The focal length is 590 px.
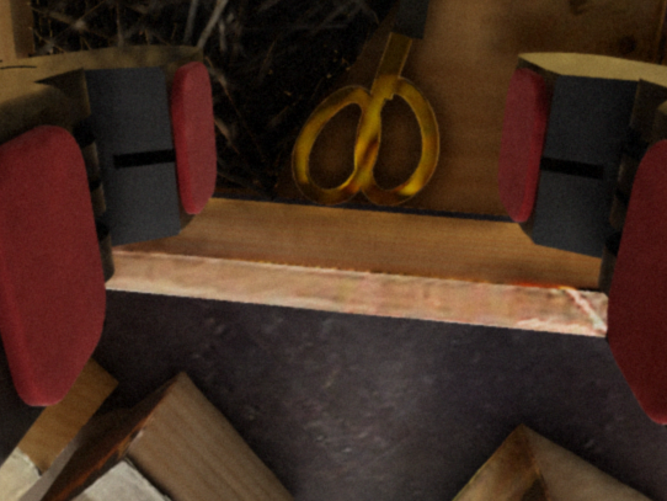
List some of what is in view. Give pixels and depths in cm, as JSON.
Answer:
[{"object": "yellow scissors", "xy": [388, 67], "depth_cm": 20.5}]

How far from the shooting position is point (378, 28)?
0.213 meters

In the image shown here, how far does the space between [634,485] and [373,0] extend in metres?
0.261

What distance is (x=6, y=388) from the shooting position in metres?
0.071

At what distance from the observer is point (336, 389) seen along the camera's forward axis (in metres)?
0.291

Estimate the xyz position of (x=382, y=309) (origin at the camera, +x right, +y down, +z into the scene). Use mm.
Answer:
(13, 16, 163)

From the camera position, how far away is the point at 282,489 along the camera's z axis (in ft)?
1.003

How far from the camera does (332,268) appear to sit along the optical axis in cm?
16.1

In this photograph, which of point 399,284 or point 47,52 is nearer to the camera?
point 399,284

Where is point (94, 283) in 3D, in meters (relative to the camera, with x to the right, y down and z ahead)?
(-0.036, 0.005, 0.091)

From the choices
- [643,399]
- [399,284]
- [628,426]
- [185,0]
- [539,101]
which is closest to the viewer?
[643,399]

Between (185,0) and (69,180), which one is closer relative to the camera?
(69,180)

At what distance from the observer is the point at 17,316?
0.069 m

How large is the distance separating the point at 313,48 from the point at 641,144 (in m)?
0.132

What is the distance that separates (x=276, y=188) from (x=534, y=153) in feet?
0.409

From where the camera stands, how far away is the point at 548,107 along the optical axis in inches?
4.93

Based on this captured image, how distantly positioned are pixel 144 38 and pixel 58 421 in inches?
6.26

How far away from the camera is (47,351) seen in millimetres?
76
